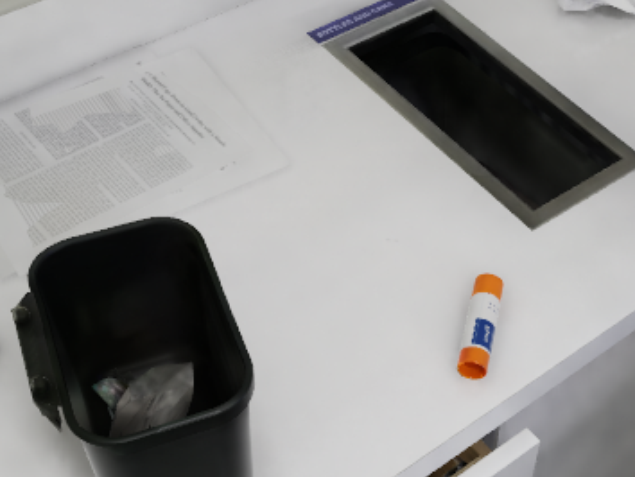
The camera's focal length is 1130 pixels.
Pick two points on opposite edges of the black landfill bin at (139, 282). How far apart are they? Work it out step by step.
Real size ≈ 14.3 cm
Edges: (39, 411), (245, 342)
Apparent size = √((245 - 39)² + (411 - 342)²) = 217 px
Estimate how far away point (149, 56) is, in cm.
123.1
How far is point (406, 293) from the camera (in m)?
1.050
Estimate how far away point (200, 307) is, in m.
0.919
